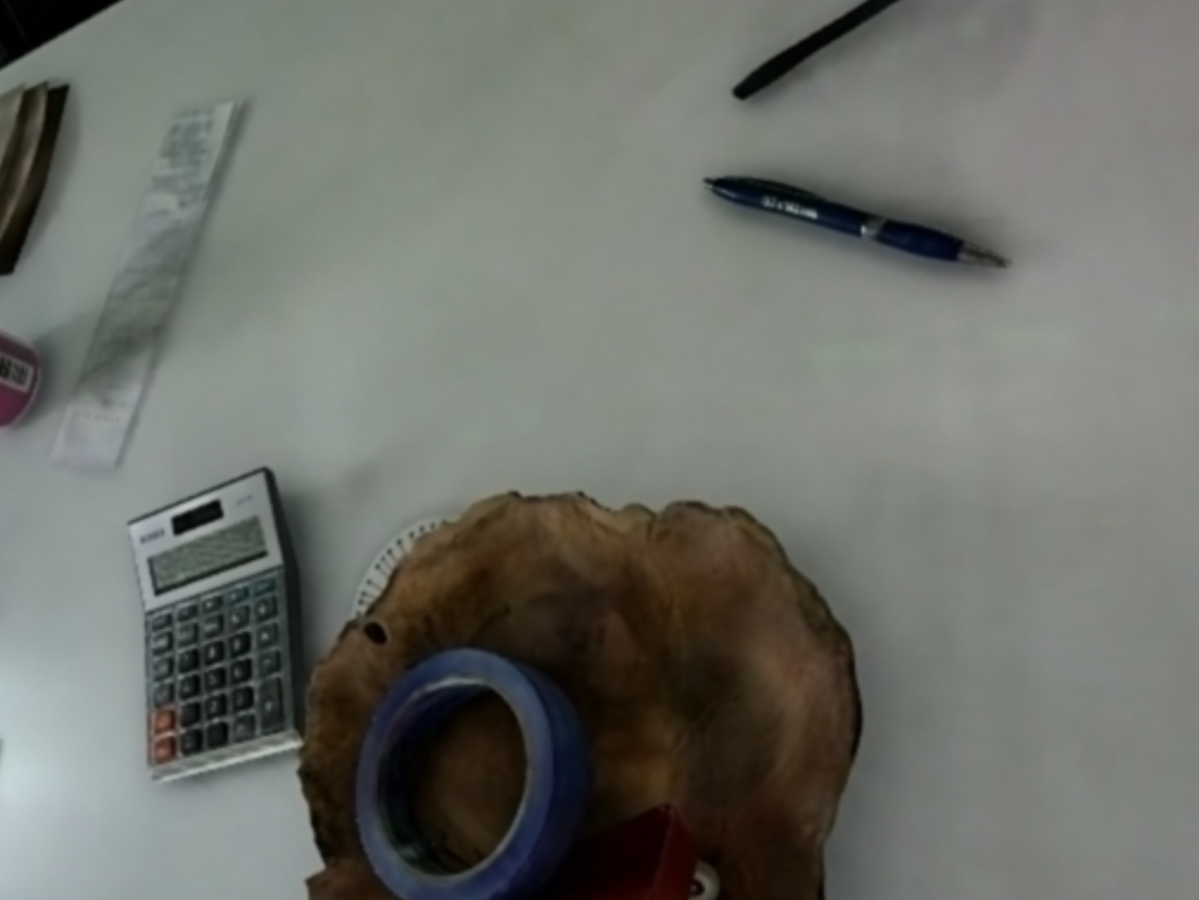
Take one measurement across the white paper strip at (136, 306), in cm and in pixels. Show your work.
Actual size ≈ 25.2 cm
Endpoints: (79, 467), (208, 107)
Size in the image = √((208 - 79)² + (467 - 107)²) = 382 px
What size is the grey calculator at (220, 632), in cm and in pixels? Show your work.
Actual size ≈ 14.3 cm
Endpoints: (209, 489), (231, 764)
Size in the image = √((231 - 209)² + (764 - 489)²) = 276 px
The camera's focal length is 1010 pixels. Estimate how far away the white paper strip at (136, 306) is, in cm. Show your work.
Depth = focal length · actual size / size in the image = 1010 · 25.2 / 382 = 66.6 cm
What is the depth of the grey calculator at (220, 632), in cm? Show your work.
Depth = focal length · actual size / size in the image = 1010 · 14.3 / 276 = 52.3 cm
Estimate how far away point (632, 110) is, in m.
0.492
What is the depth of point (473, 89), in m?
0.550
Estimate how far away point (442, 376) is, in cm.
50.8
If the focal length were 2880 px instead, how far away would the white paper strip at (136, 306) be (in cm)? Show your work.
Depth = focal length · actual size / size in the image = 2880 · 25.2 / 382 = 190.0 cm
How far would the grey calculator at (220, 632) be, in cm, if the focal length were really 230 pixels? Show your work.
Depth = focal length · actual size / size in the image = 230 · 14.3 / 276 = 11.9 cm
